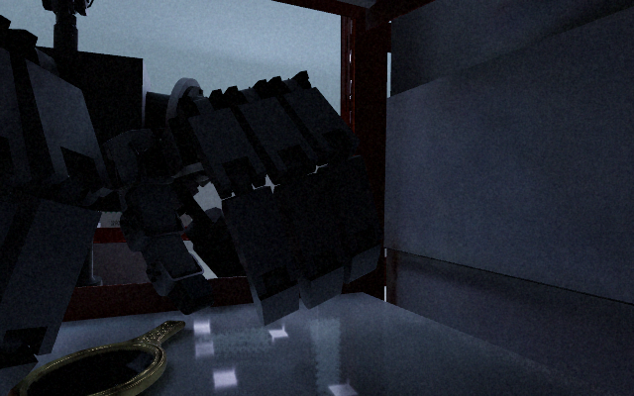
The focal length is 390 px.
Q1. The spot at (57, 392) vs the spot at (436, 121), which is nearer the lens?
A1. the spot at (57, 392)

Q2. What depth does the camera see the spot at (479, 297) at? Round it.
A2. 15 inches

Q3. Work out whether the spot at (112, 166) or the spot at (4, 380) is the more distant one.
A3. the spot at (112, 166)

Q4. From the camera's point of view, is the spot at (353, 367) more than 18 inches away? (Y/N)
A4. N

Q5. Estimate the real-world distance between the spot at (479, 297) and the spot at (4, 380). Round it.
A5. 14 inches

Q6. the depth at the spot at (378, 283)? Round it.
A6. 21 inches

